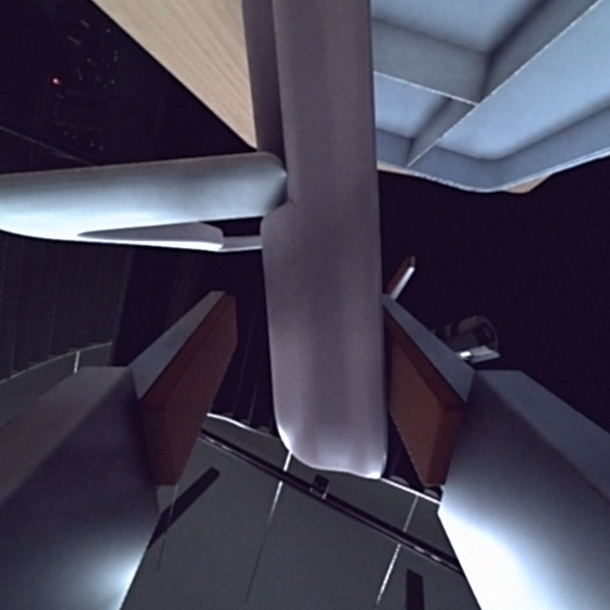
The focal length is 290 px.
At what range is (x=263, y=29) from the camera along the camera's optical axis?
66 millimetres

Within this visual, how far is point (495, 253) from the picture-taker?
59.75 inches

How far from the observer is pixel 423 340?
2.18 inches

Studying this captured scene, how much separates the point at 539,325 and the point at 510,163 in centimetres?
170.1

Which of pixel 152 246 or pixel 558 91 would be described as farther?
pixel 152 246

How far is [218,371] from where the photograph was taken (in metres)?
0.064

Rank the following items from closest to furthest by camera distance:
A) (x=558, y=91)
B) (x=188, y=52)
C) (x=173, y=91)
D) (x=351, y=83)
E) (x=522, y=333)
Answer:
(x=351, y=83)
(x=558, y=91)
(x=188, y=52)
(x=173, y=91)
(x=522, y=333)

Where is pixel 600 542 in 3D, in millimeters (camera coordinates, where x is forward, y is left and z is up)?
(22, -22, -17)

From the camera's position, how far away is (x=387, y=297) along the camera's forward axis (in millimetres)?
80

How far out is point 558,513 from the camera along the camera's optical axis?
0.082 feet

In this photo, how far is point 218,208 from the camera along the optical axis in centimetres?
6.4

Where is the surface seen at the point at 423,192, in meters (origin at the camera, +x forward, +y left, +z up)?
(1.542, -0.636, 0.605)

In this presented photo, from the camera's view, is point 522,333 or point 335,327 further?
point 522,333

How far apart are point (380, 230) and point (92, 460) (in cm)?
172.1

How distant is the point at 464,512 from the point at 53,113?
2039 mm

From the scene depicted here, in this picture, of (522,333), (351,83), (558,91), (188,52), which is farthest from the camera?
(522,333)

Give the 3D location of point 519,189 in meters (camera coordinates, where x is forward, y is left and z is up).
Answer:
(0.529, -0.395, 0.213)

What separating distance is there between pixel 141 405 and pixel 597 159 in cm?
201.6

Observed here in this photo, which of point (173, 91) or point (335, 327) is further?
point (173, 91)

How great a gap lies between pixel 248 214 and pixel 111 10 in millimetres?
493

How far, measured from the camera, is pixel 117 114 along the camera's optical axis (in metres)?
1.258

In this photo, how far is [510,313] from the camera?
1.570 m

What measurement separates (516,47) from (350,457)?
18.0 centimetres
